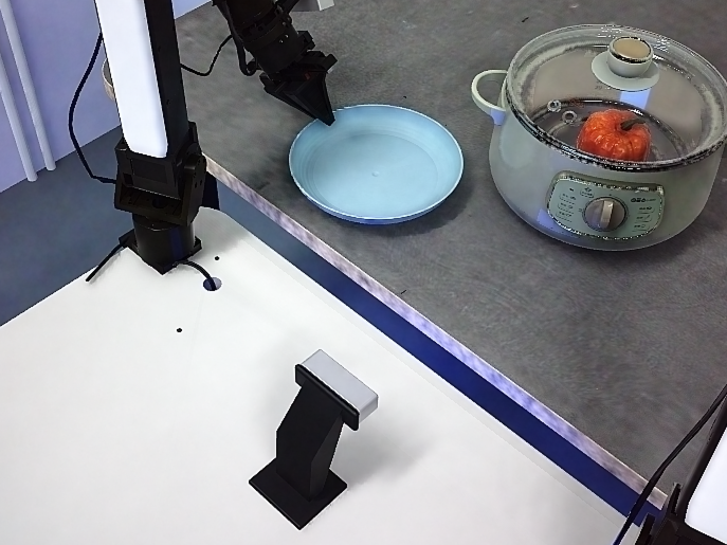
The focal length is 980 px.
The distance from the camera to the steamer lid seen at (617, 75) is 1002 mm.
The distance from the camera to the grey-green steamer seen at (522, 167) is 1027 mm.
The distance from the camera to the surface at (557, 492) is 874 mm.
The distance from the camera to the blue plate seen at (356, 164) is 1134 mm.
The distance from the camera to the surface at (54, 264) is 2027 mm.
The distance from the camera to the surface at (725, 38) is 1340 mm.
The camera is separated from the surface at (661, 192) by 974 mm.
